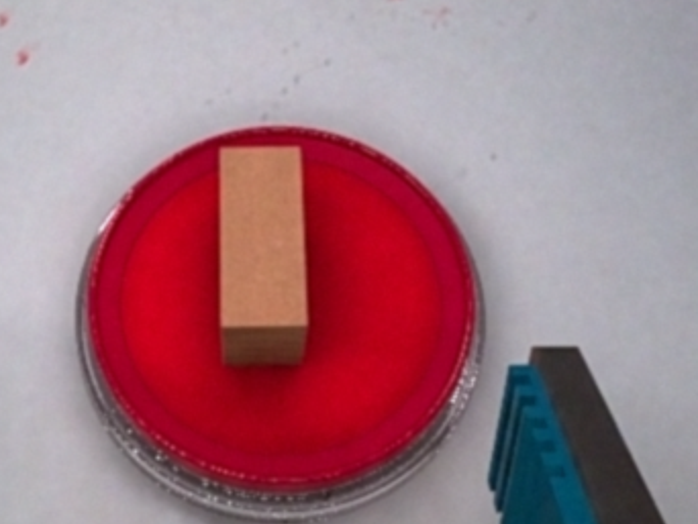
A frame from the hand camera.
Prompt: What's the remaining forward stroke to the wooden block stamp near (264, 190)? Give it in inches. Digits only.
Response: 2.4

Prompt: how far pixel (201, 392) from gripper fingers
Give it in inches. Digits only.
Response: 2.4

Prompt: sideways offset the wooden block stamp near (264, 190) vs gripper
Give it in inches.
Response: right 0.2

